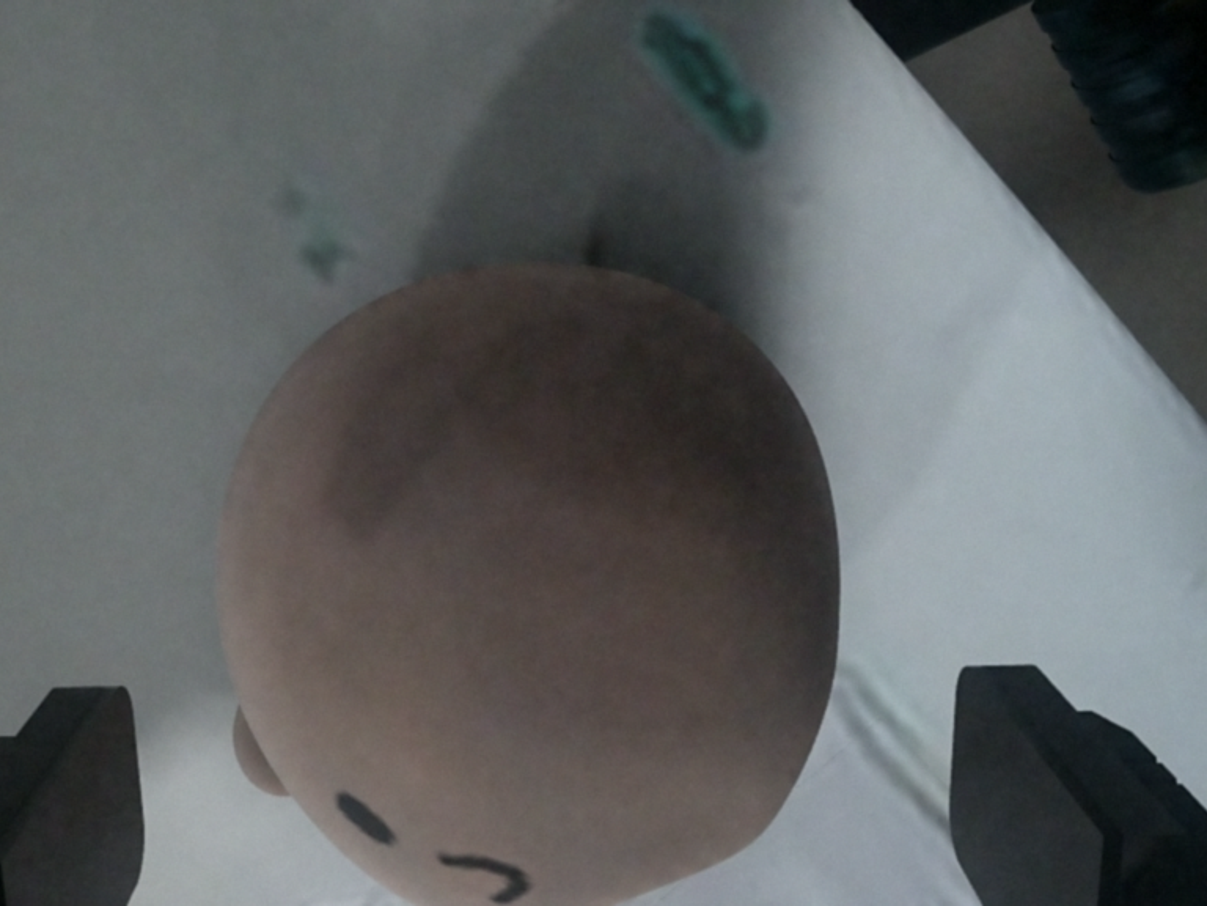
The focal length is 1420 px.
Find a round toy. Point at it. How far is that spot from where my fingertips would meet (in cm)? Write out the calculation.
Where the fingertips would meet: pixel (544, 734), depth ≈ 15.4 cm
Round toy: pixel (613, 541), depth ≈ 16.6 cm
Ahead = object depth − fingertip depth = 16.6 − 15.4 = 1.2 cm
Right of the fingertips ≈ 0.8 cm
Down from the fingertips ≈ -2.0 cm
Distance = √(ahead² + right² + down²) = √(1.2² + 0.8² + (-2.0)²) = 2.5 cm
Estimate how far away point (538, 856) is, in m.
0.17
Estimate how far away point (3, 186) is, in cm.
23.1
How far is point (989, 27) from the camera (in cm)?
94.7
